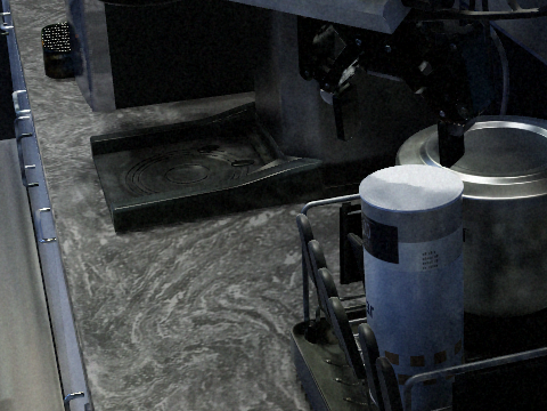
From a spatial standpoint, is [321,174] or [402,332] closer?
[402,332]

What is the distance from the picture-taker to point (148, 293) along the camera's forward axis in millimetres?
1270

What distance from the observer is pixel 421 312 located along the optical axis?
0.90m

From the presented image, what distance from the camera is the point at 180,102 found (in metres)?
1.73

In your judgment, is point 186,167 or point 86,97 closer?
point 186,167

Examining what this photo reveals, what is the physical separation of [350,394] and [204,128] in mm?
599

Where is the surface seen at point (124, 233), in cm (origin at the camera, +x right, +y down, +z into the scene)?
(-16.5, 3.1, 139.1)

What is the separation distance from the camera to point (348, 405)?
1035 millimetres

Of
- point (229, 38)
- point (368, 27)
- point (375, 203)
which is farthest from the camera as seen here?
point (229, 38)

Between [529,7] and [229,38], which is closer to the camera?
[529,7]

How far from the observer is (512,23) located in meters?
1.62

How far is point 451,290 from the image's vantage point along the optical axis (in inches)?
35.67

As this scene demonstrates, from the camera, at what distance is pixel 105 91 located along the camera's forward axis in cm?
170.4

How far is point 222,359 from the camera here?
1.16 m

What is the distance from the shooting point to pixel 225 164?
150.7 cm

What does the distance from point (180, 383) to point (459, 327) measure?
0.30 meters

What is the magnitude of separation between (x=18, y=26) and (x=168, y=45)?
48.1 cm

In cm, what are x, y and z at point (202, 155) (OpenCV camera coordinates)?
(-8.8, -6.1, 153.5)

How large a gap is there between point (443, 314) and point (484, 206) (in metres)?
0.09

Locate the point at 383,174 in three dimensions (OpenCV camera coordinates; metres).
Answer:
(0.082, -0.023, 0.920)

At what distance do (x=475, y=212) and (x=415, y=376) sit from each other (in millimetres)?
158

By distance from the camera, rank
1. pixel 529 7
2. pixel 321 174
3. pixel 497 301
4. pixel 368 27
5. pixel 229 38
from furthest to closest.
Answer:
pixel 229 38 → pixel 529 7 → pixel 321 174 → pixel 497 301 → pixel 368 27

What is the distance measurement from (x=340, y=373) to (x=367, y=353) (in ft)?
0.71
